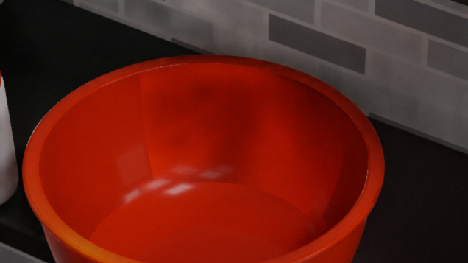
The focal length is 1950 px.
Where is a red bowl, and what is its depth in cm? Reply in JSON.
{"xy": [250, 171], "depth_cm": 68.3}
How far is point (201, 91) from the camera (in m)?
0.675
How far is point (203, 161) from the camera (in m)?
0.684
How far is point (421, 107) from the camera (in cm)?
72.7
